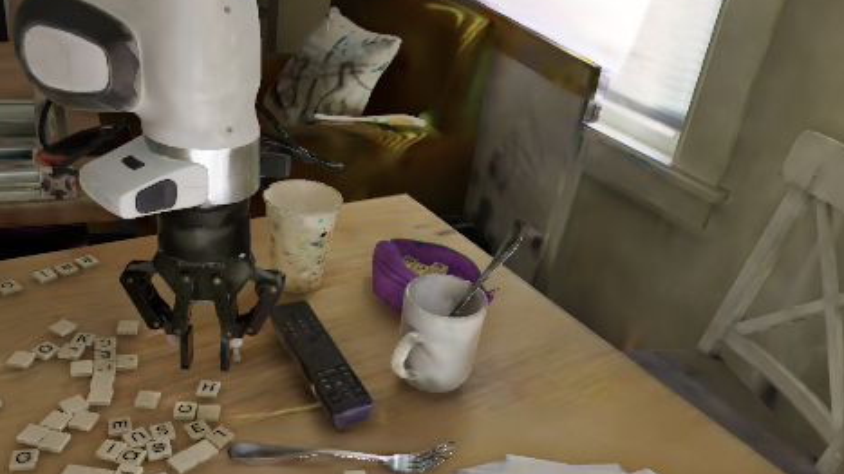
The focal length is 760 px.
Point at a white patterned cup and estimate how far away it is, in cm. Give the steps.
Pixel: (317, 207)
Edge pixels: (267, 227), (328, 243)
Size in pixels = sqrt((328 - 267)^2 + (243 - 227)^2) = 63 px
Real size: about 7.0 cm
Distance = focal length * real size / size in pixels = 760 * 7.0 / 63 = 84.4 cm
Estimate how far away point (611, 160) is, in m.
1.911
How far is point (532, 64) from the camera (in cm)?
199.4
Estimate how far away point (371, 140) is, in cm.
197.5
